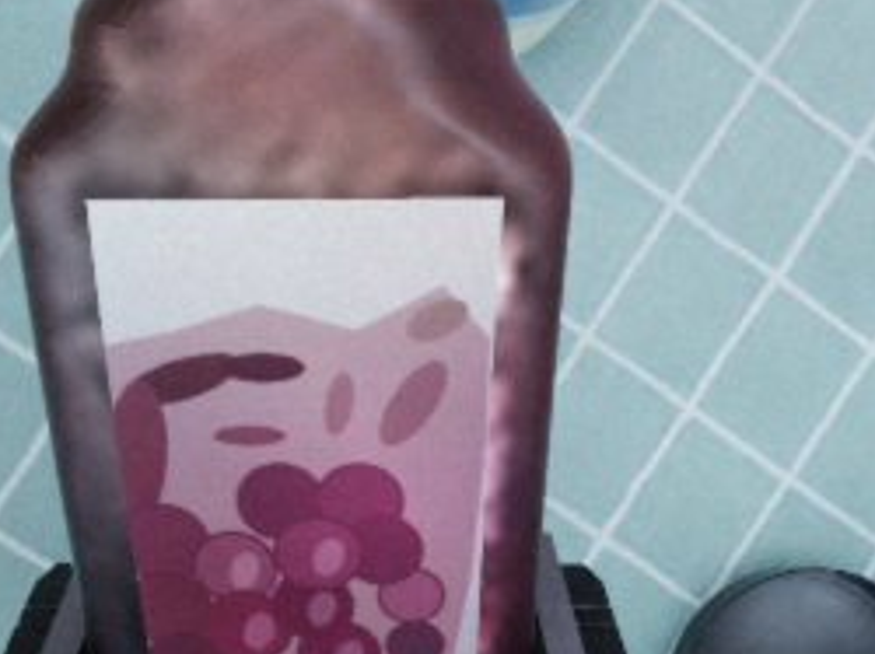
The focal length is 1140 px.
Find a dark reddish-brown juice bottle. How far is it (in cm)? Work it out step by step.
Location: (271, 340)
Edge pixels: (46, 417), (552, 411)
Apparent size = √((552 − 46)² + (417 − 411)²) = 506 px
Physical size ≈ 5.8 cm
Distance from the camera = focal length × physical size ÷ apparent size = 1140 × 5.8 ÷ 506 = 13.1 cm
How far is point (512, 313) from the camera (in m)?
0.122
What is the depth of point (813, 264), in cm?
34.5
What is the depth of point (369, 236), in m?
0.117
